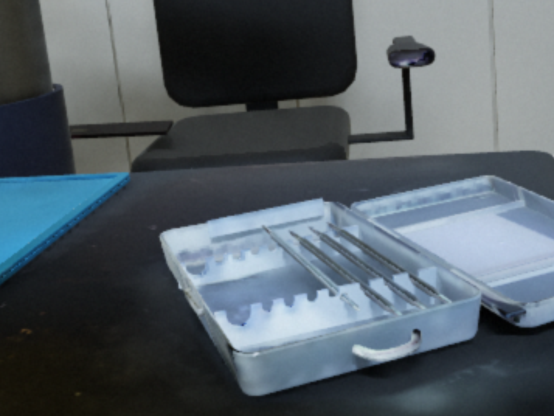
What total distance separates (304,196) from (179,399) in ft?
0.623

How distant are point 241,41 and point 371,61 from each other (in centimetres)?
53.2

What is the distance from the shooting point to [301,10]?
1.620 m

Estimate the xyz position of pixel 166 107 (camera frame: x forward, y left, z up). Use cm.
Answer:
(220.0, 31.0, 28.2)

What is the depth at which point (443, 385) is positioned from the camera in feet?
0.734

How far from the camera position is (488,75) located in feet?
6.713

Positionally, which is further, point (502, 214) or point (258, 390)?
point (502, 214)

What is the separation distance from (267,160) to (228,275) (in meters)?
0.980

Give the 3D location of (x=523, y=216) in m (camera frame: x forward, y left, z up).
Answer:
(0.328, -0.097, -0.003)

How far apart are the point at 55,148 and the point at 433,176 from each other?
462 mm

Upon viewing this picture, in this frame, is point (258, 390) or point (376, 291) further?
point (376, 291)

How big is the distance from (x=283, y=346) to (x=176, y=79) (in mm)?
1524

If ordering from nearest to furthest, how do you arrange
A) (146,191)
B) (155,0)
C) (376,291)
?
(376,291), (146,191), (155,0)

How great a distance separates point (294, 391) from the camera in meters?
0.226

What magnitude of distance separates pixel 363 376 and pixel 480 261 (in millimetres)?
78

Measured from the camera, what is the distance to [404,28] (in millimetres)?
2039

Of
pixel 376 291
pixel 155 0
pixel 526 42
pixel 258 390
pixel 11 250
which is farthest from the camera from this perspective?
pixel 526 42

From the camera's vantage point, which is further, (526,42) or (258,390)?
(526,42)

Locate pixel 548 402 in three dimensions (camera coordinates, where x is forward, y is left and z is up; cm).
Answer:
(21.3, -6.7, -4.8)

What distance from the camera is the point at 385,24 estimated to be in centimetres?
204.2

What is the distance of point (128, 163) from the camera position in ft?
7.452

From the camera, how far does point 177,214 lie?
0.391 meters

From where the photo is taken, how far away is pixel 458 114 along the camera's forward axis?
6.849ft
